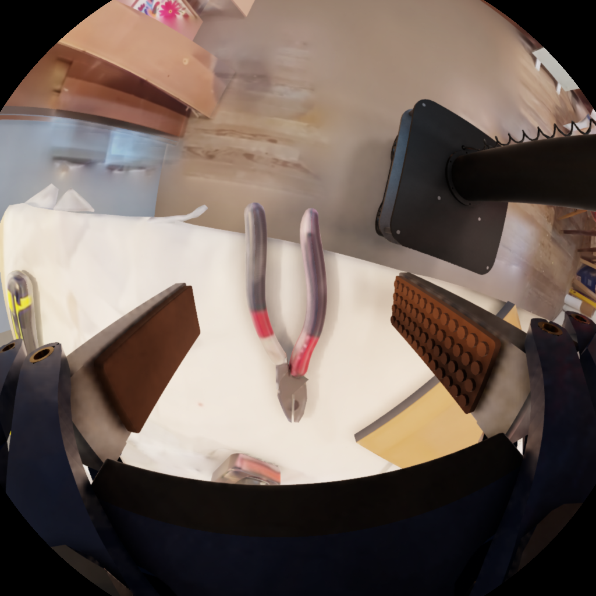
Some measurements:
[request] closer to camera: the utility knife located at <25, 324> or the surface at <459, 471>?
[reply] the surface at <459, 471>
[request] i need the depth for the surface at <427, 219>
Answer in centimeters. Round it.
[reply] 65 centimeters
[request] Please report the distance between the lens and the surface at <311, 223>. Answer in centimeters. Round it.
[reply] 15 centimeters
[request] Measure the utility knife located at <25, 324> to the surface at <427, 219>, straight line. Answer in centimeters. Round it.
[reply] 92 centimeters
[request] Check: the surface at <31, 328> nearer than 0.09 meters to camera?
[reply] no
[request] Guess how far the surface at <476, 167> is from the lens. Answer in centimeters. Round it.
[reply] 47 centimeters
